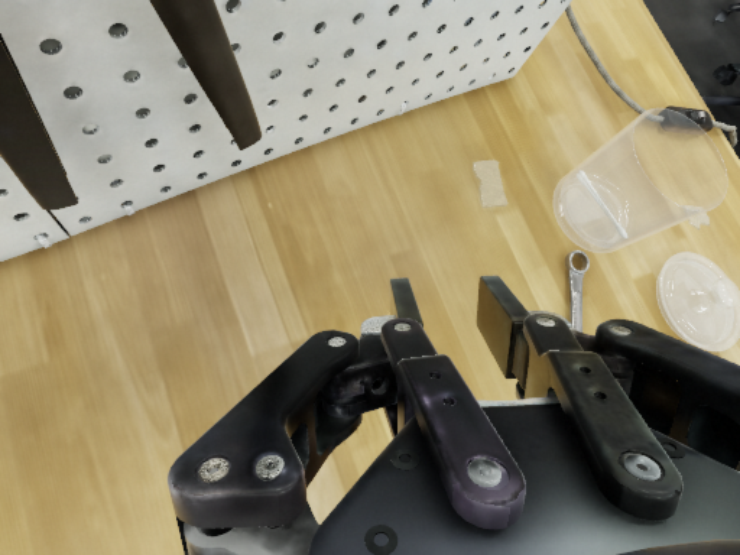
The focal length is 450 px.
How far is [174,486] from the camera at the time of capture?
0.08 meters

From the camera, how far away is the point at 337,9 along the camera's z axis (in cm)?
24.0

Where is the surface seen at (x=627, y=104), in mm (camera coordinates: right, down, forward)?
(267, -179, 464)

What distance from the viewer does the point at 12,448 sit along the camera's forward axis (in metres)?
0.25

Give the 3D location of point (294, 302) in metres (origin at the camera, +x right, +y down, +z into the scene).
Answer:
(-0.053, 0.018, 0.315)

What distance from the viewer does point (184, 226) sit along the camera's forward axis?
0.31 metres

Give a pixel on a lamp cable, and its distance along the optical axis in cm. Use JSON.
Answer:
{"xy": [580, 38], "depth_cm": 45.4}

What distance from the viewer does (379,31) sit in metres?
0.28

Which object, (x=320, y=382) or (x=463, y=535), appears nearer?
(x=463, y=535)

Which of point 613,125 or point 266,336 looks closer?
point 266,336

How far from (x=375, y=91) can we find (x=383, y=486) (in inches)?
12.23

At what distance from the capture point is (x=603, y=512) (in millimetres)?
72

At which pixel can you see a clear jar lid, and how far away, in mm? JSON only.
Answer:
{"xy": [685, 295], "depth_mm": 399}

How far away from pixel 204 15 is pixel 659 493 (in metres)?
0.15

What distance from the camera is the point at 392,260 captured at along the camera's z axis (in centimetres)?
34.6

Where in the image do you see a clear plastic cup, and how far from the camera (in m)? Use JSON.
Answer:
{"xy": [654, 194], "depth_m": 0.314}

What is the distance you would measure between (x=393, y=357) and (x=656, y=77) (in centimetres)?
56.9

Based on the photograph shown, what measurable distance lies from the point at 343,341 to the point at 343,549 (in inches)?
2.23

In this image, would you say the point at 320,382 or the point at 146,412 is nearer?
the point at 320,382

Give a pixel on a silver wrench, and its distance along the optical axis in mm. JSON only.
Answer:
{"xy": [577, 292], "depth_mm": 378}

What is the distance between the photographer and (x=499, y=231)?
38.3cm
